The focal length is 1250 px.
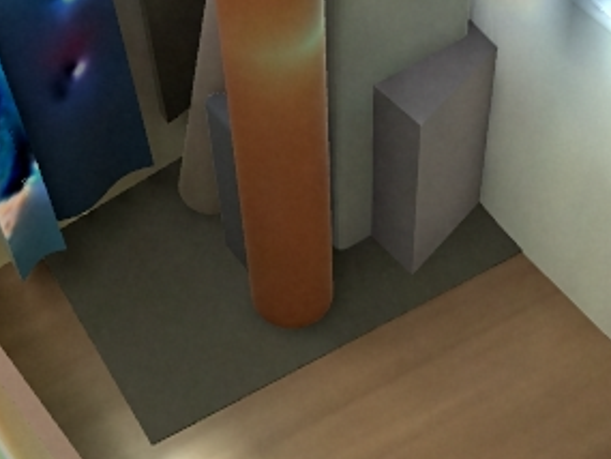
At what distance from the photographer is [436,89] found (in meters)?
1.422

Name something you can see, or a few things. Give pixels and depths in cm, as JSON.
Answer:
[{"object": "orange roll", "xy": [290, 185], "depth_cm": 134.6}]

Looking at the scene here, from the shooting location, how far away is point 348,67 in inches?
54.35

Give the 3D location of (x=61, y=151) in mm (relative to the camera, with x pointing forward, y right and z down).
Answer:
(1471, -291, -93)

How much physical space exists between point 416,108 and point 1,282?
612 millimetres

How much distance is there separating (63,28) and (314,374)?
51.5cm

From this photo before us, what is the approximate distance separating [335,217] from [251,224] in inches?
7.65

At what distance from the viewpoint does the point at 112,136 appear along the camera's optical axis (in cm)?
153.0

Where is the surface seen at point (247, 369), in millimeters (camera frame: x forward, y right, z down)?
(1538, -72, 173)

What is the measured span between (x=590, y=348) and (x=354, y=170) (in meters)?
0.359

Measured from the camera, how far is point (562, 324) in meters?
1.569

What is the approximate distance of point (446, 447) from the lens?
1.472m

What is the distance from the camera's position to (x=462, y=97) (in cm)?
144.6

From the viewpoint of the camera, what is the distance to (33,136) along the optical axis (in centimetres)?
144.2

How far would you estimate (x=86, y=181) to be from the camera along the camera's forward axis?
5.009 feet
